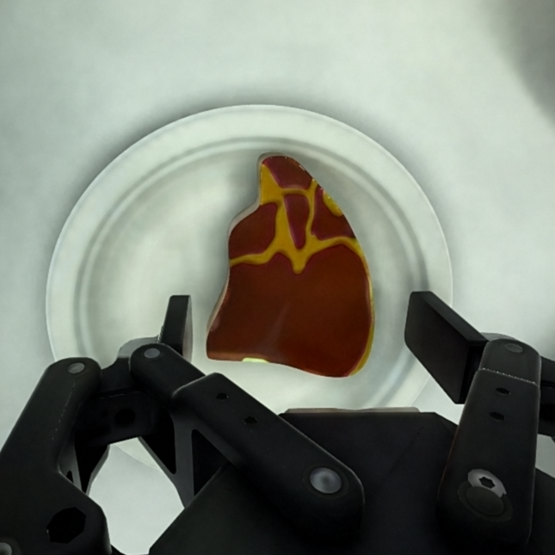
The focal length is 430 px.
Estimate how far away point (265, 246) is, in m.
0.150
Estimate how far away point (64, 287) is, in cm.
15.1
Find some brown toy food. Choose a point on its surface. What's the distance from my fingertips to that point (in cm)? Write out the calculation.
Where the fingertips would meet: at (293, 303), depth ≈ 16.9 cm
Brown toy food: at (274, 292), depth ≈ 15.7 cm
Forward = object depth - fingertip depth = 15.7 - 16.9 = -1.2 cm
Right of the fingertips ≈ -0.9 cm
Down from the fingertips ≈ -0.5 cm
Straight-line distance = √(forward² + right² + down²) = √((-1.2)² + (-0.9)² + (-0.5)²) = 1.6 cm
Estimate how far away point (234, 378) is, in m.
0.181
